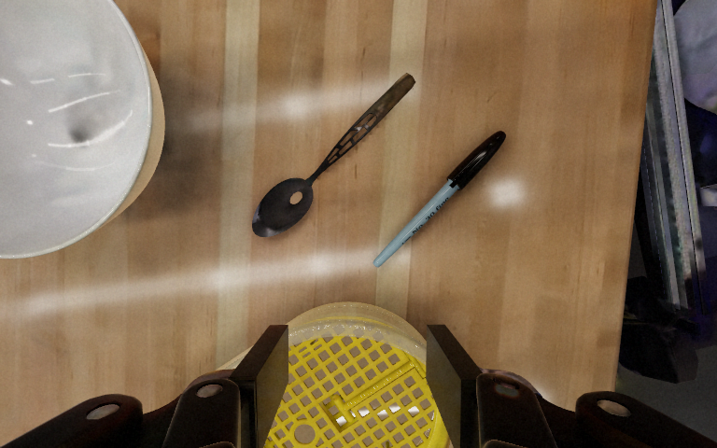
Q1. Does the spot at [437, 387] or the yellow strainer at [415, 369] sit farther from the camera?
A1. the yellow strainer at [415, 369]

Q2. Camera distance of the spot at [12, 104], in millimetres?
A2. 208mm

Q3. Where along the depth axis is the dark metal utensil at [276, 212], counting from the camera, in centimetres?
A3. 23.4cm

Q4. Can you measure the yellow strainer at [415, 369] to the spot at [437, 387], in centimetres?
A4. 14.7cm

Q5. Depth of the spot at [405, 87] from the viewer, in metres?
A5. 0.228m

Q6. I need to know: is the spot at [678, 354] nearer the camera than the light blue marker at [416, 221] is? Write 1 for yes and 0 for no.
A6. 0

